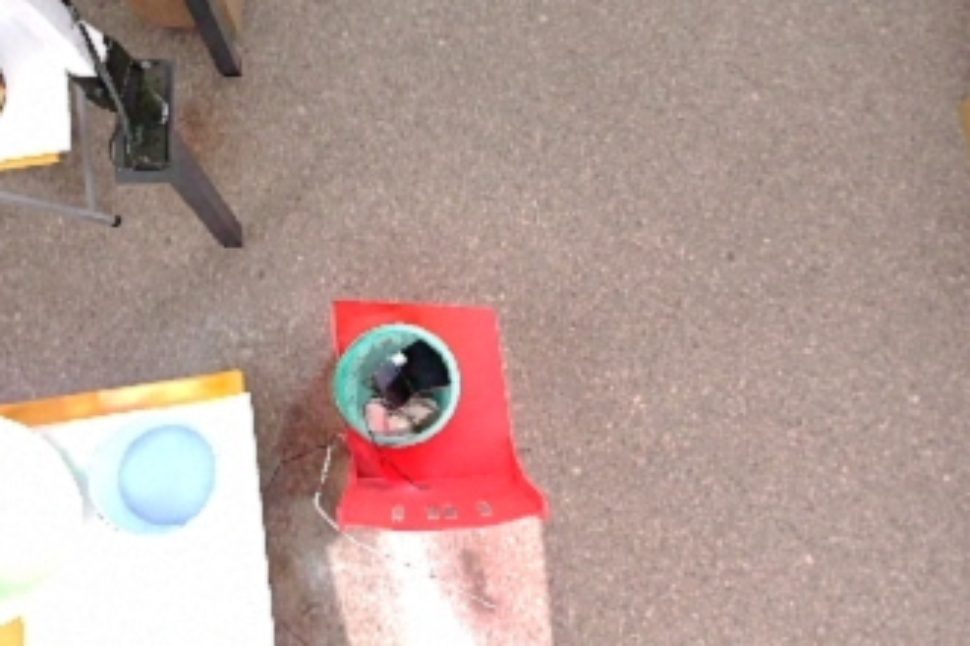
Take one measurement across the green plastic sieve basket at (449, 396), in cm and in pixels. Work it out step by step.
Physical size ~ 24.4 cm
Opposite edges: (333, 384), (459, 384)
Size in pixels = 459 - 333 = 126 px
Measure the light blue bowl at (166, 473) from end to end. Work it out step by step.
Physical size ~ 20.4 cm
Opposite edges: (156, 410), (156, 539)
Size in pixels = 539 - 410 = 129 px
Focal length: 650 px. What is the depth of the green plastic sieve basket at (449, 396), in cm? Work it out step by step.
Distance = focal length * physical size / size in pixels = 650 * 24.4 / 126 = 125.9 cm
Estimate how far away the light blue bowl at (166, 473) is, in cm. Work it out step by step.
Distance = focal length * physical size / size in pixels = 650 * 20.4 / 129 = 102.8 cm
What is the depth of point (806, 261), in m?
1.685
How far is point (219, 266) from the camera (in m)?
1.639
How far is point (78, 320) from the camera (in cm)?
161.3
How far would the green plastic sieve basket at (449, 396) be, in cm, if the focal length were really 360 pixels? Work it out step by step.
Distance = focal length * physical size / size in pixels = 360 * 24.4 / 126 = 69.7 cm
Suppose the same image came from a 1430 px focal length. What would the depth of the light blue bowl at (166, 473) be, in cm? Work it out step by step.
Distance = focal length * physical size / size in pixels = 1430 * 20.4 / 129 = 226.1 cm
